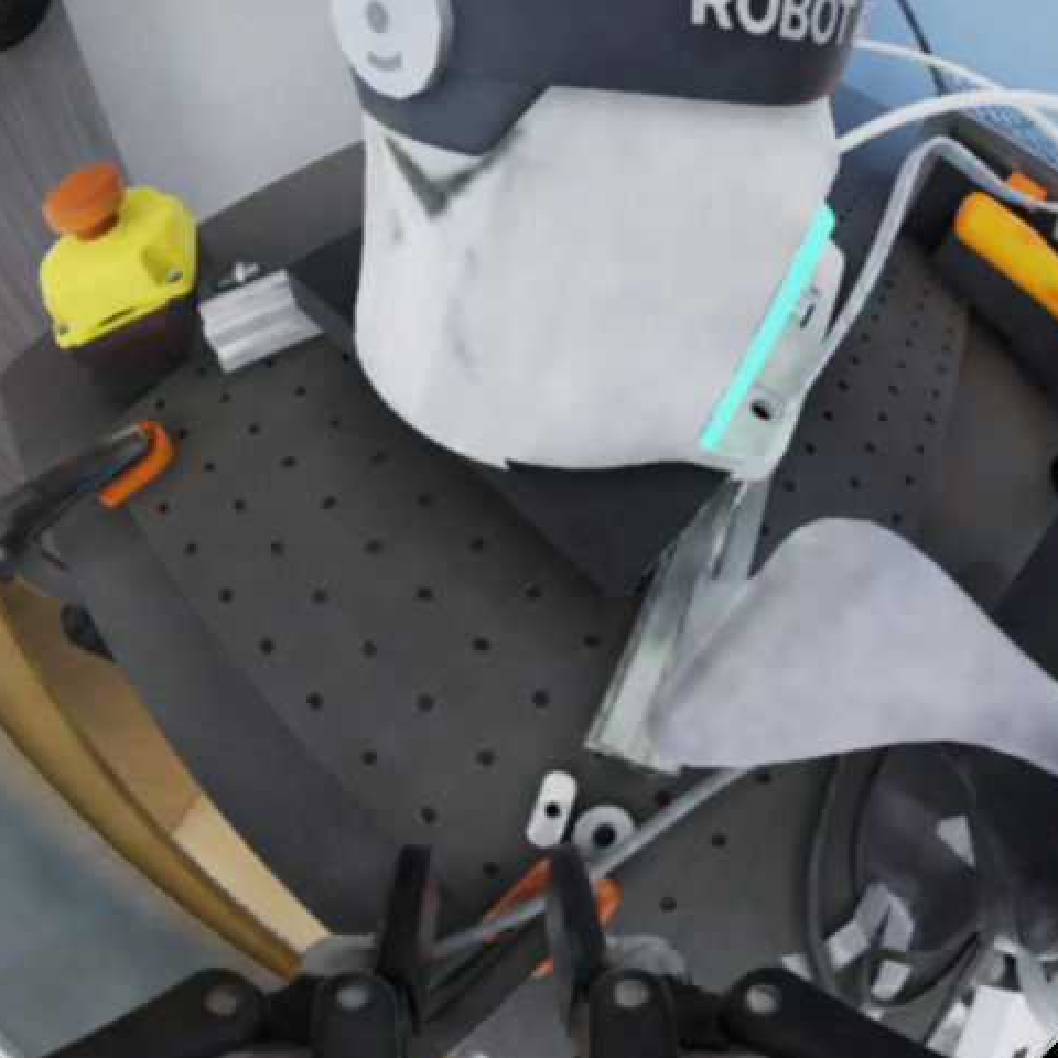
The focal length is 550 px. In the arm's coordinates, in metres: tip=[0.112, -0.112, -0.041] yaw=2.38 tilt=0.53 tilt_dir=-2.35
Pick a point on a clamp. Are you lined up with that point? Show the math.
Clamp: at (9, 545)
Spot straight below the gripper: (487, 843)
Offset right in the image ≈ -0.188 m
Offset up in the image ≈ 0.083 m
Image right, in the arm's axes = (cos(yaw), sin(yaw)) = (cos(2.38), sin(2.38)) = (-0.724, 0.690)
Image up, in the arm's axes = (-sin(yaw), cos(yaw)) = (-0.690, -0.724)
Move = offset right · image right + offset up · image up = -0.188 · (-0.724, 0.690) + 0.083 · (-0.690, -0.724) = (0.079, -0.190) m
Goal = tip + move = (0.112, -0.112) + (0.079, -0.190) = (0.191, -0.302) m
Length of the move = √(0.079² + (-0.190)²) = 0.206 m
Lined up (within 0.02 m)? 0.206 ≥ 0.02, so no
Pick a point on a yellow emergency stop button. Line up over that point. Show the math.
Yellow emergency stop button: at (100, 292)
Spot straight below the gripper: (487, 843)
Offset right in the image ≈ -0.168 m
Offset up in the image ≈ 0.191 m
Image right, in the arm's axes = (cos(yaw), sin(yaw)) = (cos(2.38), sin(2.38)) = (-0.724, 0.690)
Image up, in the arm's axes = (-sin(yaw), cos(yaw)) = (-0.690, -0.724)
Move = offset right · image right + offset up · image up = -0.168 · (-0.724, 0.690) + 0.191 · (-0.690, -0.724) = (-0.010, -0.254) m
Goal = tip + move = (0.112, -0.112) + (-0.010, -0.254) = (0.102, -0.366) m
Length of the move = √((-0.010)² + (-0.254)²) = 0.254 m
Lined up already (within 0.02 m)? 0.254 ≥ 0.02, so no
